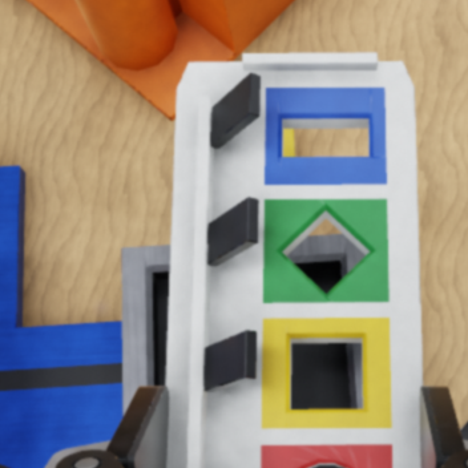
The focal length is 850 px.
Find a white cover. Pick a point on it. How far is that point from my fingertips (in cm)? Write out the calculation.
Where the fingertips would meet: at (296, 411), depth ≈ 21.8 cm
White cover: at (233, 128), depth ≈ 21.0 cm
Ahead = object depth − fingertip depth = 21.0 − 21.8 = -0.8 cm
Right of the fingertips ≈ -1.5 cm
Down from the fingertips ≈ -7.0 cm
Total distance = √(ahead² + right² + down²) = √((-0.8)² + (-1.5)² + (-7.0)²) = 7.2 cm
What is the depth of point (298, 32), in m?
0.37
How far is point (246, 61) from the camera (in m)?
0.23
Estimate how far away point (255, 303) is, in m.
0.21
